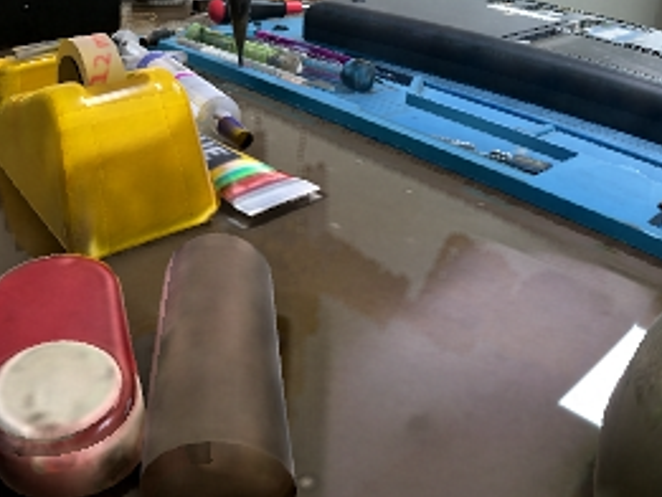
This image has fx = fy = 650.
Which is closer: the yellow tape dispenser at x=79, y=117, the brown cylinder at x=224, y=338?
the brown cylinder

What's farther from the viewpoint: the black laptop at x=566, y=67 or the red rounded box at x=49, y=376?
the black laptop

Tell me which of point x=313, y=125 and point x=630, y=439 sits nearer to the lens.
point x=630, y=439

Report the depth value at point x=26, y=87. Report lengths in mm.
217 mm

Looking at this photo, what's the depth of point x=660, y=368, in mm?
88 mm

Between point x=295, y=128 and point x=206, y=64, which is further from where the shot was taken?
point x=206, y=64

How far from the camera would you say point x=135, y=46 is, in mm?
335 mm

